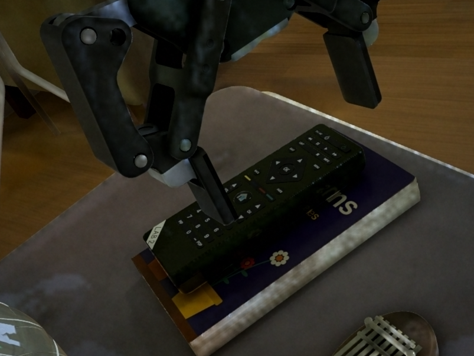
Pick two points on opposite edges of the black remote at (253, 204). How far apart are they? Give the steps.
Physical size: about 15.8 cm
Endpoints: (161, 267), (350, 140)
Size in the image = sqrt((350 - 161)^2 + (267 - 140)^2) = 228 px
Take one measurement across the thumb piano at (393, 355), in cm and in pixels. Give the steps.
Physical size: about 5.7 cm
Endpoints: (332, 355), (438, 355)
Size in the image = 438 - 332 = 106 px
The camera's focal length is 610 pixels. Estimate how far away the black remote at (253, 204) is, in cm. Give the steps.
Depth = focal length * physical size / size in the image = 610 * 15.8 / 228 = 42.3 cm
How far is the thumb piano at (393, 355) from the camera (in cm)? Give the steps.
Depth = focal length * physical size / size in the image = 610 * 5.7 / 106 = 32.8 cm
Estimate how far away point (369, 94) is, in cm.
28.7
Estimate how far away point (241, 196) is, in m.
0.427
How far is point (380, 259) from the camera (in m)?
0.409
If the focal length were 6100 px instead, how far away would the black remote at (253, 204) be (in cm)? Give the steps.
Depth = focal length * physical size / size in the image = 6100 * 15.8 / 228 = 422.7 cm
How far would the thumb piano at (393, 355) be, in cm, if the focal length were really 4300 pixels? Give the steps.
Depth = focal length * physical size / size in the image = 4300 * 5.7 / 106 = 231.2 cm
